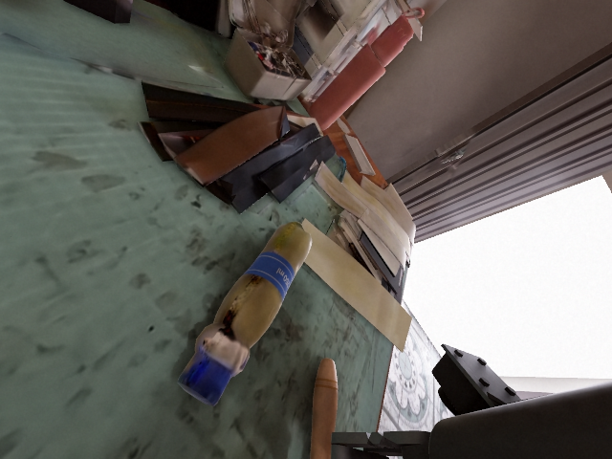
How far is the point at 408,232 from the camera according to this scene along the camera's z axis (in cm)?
60.1

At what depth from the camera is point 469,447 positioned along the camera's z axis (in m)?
0.066

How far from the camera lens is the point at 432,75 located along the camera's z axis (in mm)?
1358

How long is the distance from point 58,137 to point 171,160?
76 mm

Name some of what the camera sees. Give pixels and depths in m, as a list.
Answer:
- plastic bottle (278, 263): 0.202 m
- hand roller (325, 398): 0.204 m
- brown leather strip (213, 158): 0.241 m
- cream leather strip (386, 319): 0.352 m

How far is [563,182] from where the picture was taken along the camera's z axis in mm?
1221

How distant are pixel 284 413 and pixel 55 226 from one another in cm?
23.2

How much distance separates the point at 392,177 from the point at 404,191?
0.132 m

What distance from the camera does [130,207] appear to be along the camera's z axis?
178 millimetres

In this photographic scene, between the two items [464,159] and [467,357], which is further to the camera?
[464,159]

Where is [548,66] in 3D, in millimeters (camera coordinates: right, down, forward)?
(1284, -864, 1125)

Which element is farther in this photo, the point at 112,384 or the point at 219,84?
the point at 219,84

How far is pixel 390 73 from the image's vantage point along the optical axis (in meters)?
1.458

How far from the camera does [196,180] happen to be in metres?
0.222

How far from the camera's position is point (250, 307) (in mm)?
163

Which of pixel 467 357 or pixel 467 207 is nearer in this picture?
pixel 467 357

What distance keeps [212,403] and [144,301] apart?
0.286 feet

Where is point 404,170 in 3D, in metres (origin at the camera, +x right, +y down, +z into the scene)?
(0.541, -0.321, 1.161)
